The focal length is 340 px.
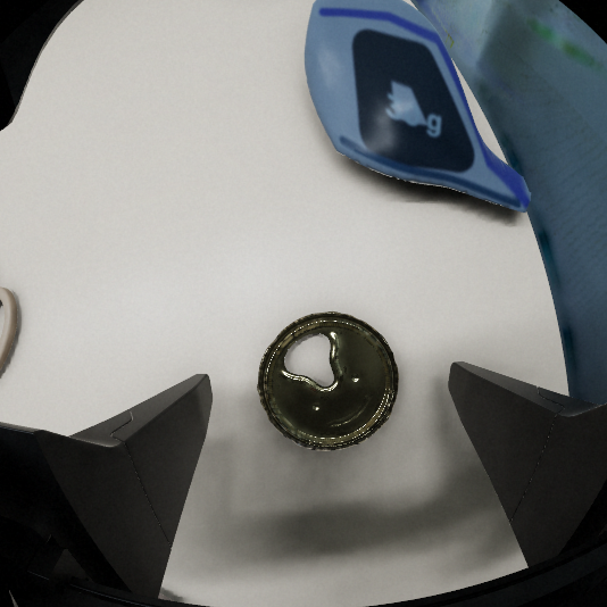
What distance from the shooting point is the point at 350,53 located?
0.383 ft

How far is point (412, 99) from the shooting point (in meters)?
0.111

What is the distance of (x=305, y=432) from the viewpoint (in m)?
0.124

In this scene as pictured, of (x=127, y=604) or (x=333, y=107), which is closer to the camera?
(x=127, y=604)

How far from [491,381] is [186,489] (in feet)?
0.299

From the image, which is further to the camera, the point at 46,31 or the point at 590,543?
the point at 590,543

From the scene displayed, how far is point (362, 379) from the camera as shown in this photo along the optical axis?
12.6cm

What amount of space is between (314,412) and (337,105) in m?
0.122

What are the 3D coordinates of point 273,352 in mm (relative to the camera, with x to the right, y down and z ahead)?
(-11, 18, 126)

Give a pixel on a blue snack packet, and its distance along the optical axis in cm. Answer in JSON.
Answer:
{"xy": [376, 94], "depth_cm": 11.5}

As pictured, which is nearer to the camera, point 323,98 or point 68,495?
point 68,495

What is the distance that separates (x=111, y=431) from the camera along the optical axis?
0.206 feet

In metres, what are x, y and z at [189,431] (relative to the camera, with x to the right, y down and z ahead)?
(-0.032, 0.036, 0.088)

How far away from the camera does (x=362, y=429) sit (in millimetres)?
123

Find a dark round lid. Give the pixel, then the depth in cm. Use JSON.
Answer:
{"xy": [343, 426], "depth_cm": 12.4}

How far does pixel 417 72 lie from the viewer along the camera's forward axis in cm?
11.2

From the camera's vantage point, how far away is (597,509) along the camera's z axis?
0.044m

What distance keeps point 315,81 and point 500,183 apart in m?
0.088
